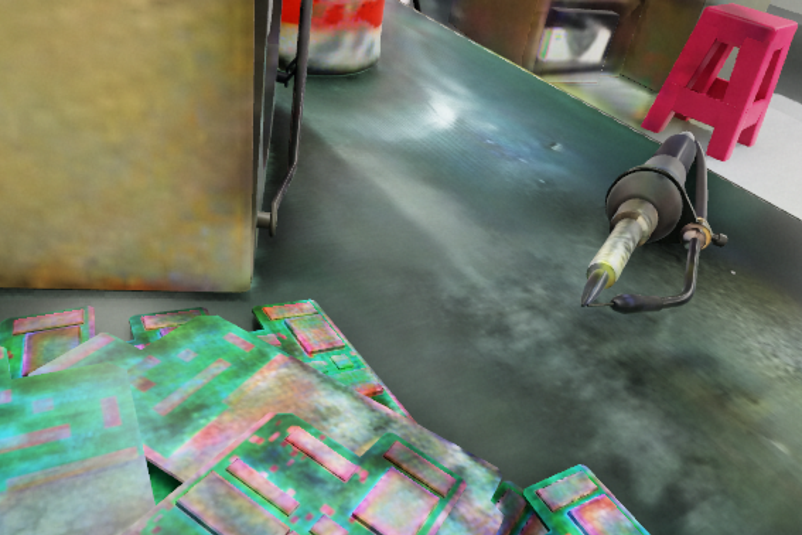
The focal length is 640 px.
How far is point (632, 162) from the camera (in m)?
0.30
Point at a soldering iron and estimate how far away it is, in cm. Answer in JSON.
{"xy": [638, 215], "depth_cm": 20.6}
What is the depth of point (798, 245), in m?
0.26
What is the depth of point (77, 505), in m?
0.10
